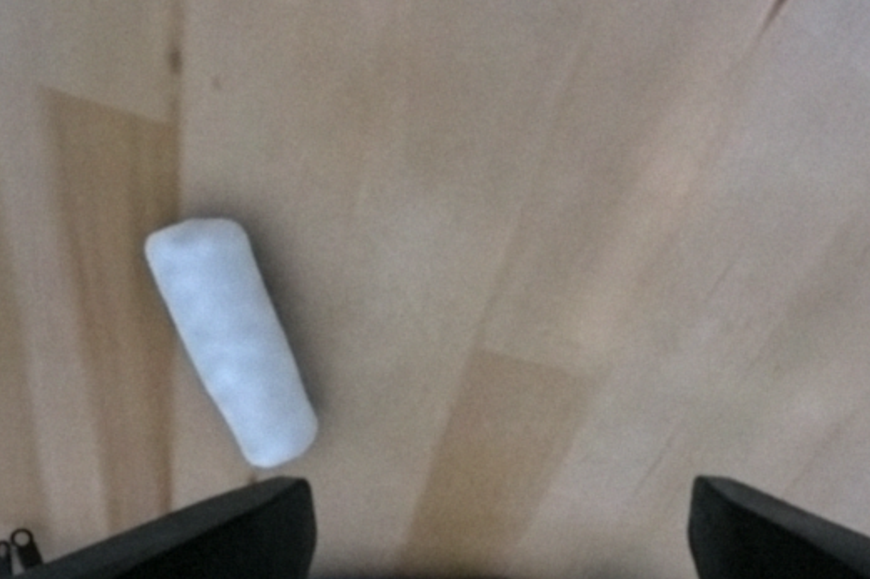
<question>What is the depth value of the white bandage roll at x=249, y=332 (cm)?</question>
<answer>Roughly 15.8 cm.</answer>
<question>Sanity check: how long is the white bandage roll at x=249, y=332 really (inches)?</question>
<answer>Roughly 3.0 in.</answer>
